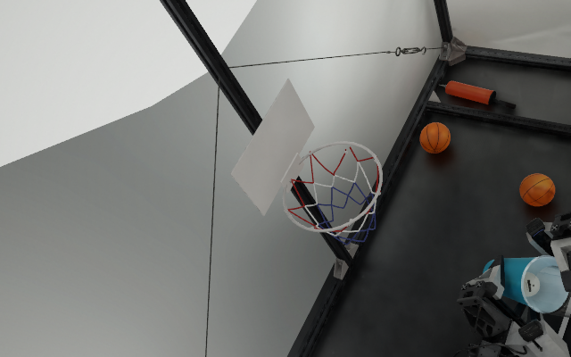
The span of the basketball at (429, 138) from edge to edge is 6 cm.
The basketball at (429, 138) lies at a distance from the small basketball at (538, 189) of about 25 cm.
